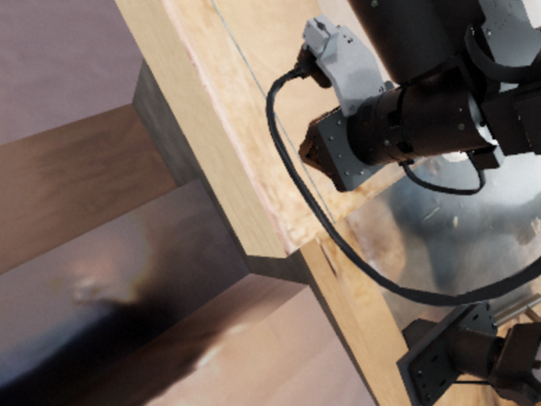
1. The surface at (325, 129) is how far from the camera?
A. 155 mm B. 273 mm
B.
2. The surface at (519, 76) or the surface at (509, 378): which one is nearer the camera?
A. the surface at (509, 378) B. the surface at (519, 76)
B.
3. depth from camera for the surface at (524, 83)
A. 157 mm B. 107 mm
A.
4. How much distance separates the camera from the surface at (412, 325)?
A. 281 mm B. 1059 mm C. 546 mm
C.
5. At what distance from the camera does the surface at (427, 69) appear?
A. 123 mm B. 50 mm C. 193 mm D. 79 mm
C.
